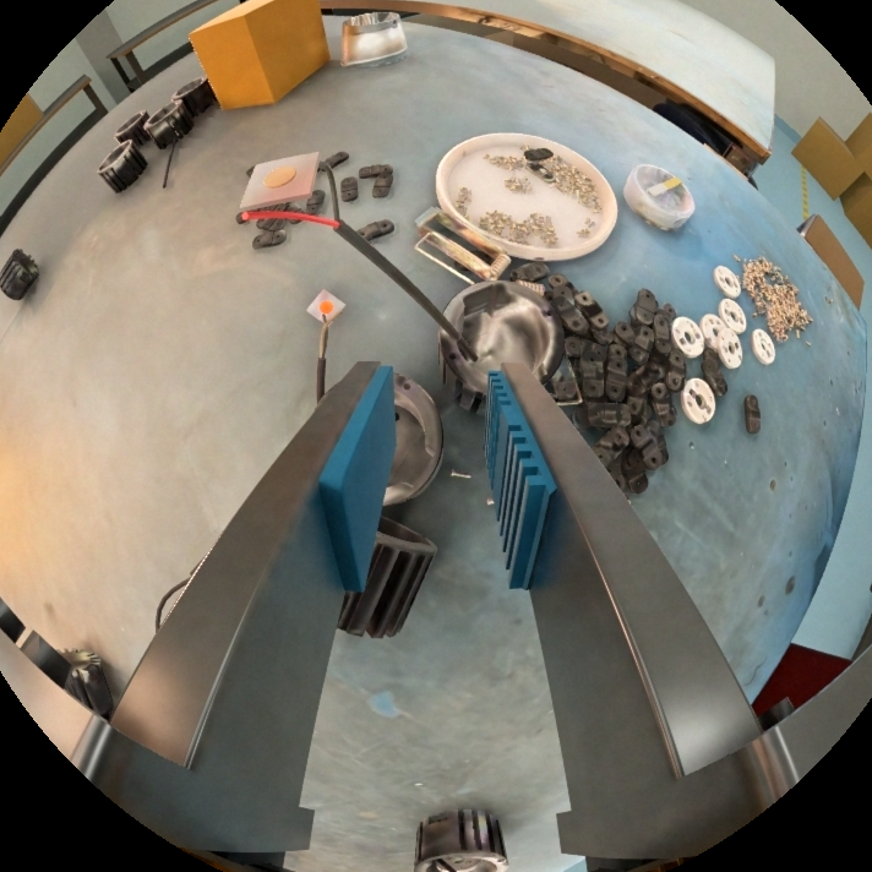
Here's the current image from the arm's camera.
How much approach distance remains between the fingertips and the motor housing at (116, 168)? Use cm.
19.3 centimeters.
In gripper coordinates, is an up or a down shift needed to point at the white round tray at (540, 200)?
Up.
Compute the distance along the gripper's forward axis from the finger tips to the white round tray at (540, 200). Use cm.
15.5 centimeters.
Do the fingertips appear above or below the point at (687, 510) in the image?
Above.
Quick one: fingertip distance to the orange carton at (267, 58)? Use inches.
14.9 inches.
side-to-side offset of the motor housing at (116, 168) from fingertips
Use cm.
Left: 32.9 centimeters.
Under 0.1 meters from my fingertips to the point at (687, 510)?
No.
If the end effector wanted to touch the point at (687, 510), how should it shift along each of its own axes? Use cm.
Right: 13.0 centimeters / down: 7.8 centimeters / forward: 4.1 centimeters.
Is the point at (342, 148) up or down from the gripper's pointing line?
Up.
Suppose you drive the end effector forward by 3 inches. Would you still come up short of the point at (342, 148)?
Yes.
